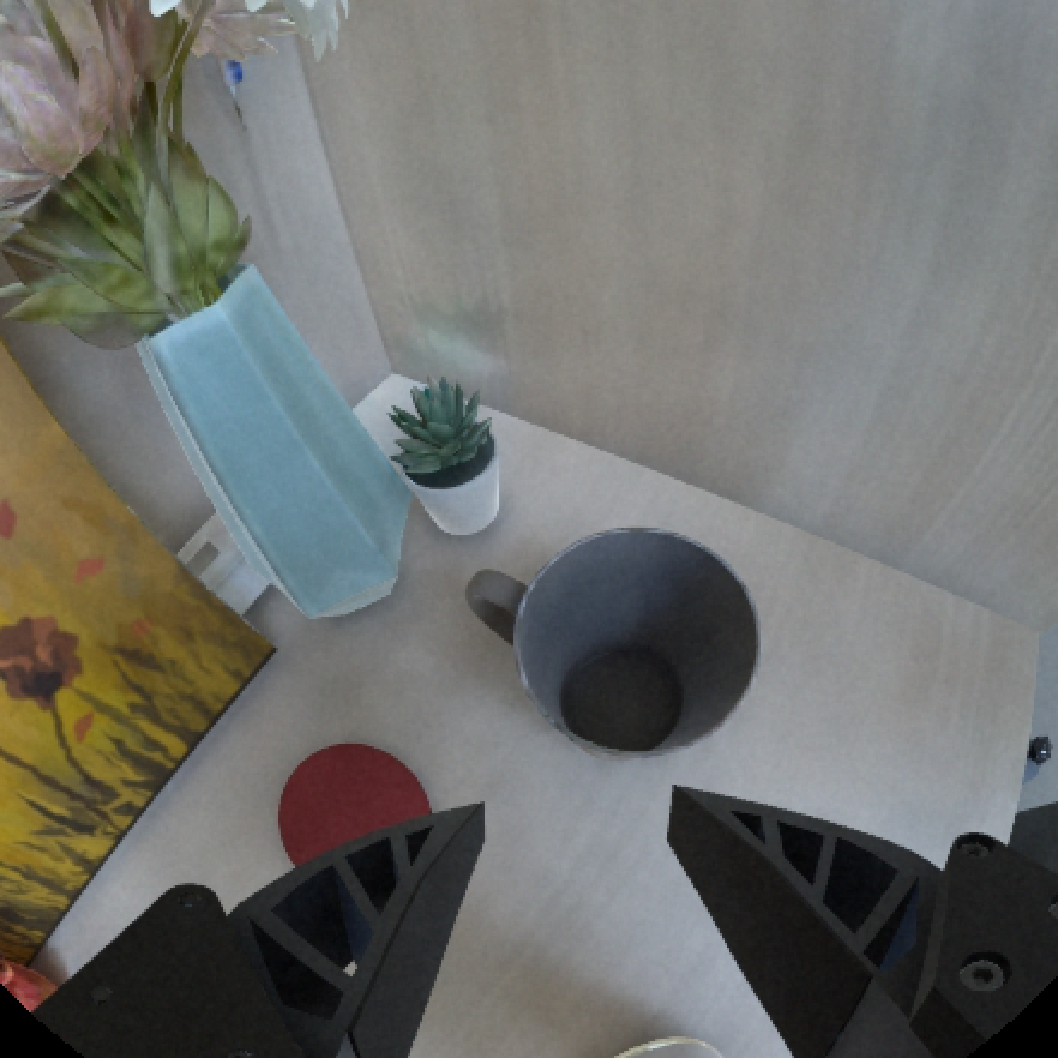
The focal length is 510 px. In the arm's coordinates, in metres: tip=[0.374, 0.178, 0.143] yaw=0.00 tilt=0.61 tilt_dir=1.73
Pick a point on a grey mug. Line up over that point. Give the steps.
Grey mug: pixel (632, 636)
Spot straight below the gripper: (581, 824)
Offset right in the image ≈ 0.030 m
Offset up in the image ≈ 0.095 m
Image right, in the arm's axes = (cos(yaw), sin(yaw)) = (cos(0.00), sin(0.00)) = (1.000, 0.000)
Image up, in the arm's axes = (-sin(yaw), cos(yaw)) = (0.000, 1.000)
Move = offset right × image right + offset up × image up = 0.030 × (1.000, 0.000) + 0.095 × (0.000, 1.000) = (0.030, 0.095) m
New position = tip + move = (0.374, 0.178) + (0.030, 0.095) = (0.404, 0.273) m
Distance to move = √(0.030² + 0.095²) = 0.100 m
Lined up to begin with (within 0.02 m)? 0.100 ≥ 0.02, so no
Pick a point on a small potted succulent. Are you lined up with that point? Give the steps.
Small potted succulent: pixel (461, 476)
Spot straight below the gripper: (581, 824)
Offset right in the image ≈ -0.057 m
Offset up in the image ≈ 0.179 m
Image right, in the arm's axes = (cos(yaw), sin(yaw)) = (cos(0.00), sin(0.00)) = (1.000, 0.000)
Image up, in the arm's axes = (-sin(yaw), cos(yaw)) = (0.000, 1.000)
Move = offset right × image right + offset up × image up = -0.057 × (1.000, 0.000) + 0.179 × (0.000, 1.000) = (-0.057, 0.179) m
New position = tip + move = (0.374, 0.178) + (-0.057, 0.179) = (0.317, 0.357) m
Distance to move = √((-0.057)² + 0.179²) = 0.188 m
Lined up (within 0.02 m)? 0.188 ≥ 0.02, so no
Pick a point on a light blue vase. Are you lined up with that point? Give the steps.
Light blue vase: pixel (236, 425)
Spot straight below the gripper: (581, 824)
Offset right in the image ≈ -0.126 m
Offset up in the image ≈ 0.128 m
Image right, in the arm's axes = (cos(yaw), sin(yaw)) = (cos(0.00), sin(0.00)) = (1.000, 0.000)
Image up, in the arm's axes = (-sin(yaw), cos(yaw)) = (0.000, 1.000)
Move = offset right × image right + offset up × image up = -0.126 × (1.000, 0.000) + 0.128 × (0.000, 1.000) = (-0.126, 0.128) m
New position = tip + move = (0.374, 0.178) + (-0.126, 0.128) = (0.248, 0.306) m
Distance to move = √((-0.126)² + 0.128²) = 0.180 m
Lined up (within 0.02 m)? 0.180 ≥ 0.02, so no
